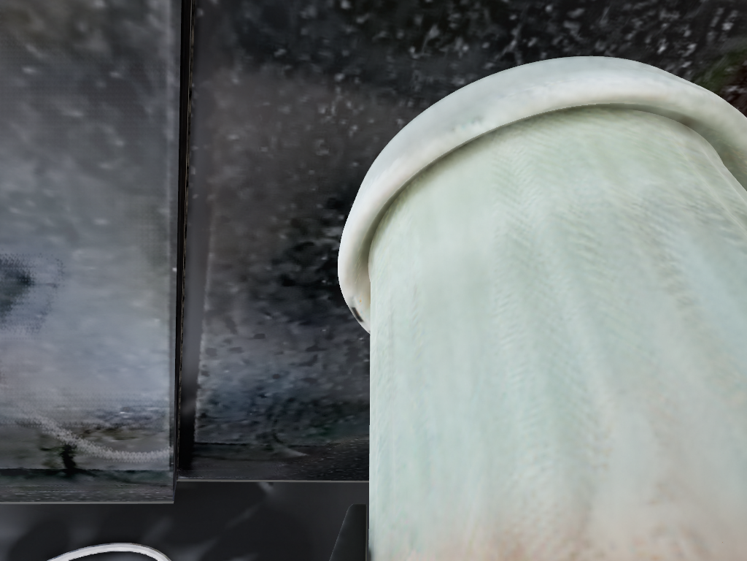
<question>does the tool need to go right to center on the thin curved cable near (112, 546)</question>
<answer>no</answer>
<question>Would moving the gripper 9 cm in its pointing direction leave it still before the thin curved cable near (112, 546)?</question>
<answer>yes</answer>
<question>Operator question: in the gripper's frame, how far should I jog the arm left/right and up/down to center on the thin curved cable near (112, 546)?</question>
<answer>left 22.1 cm, down 32.7 cm</answer>
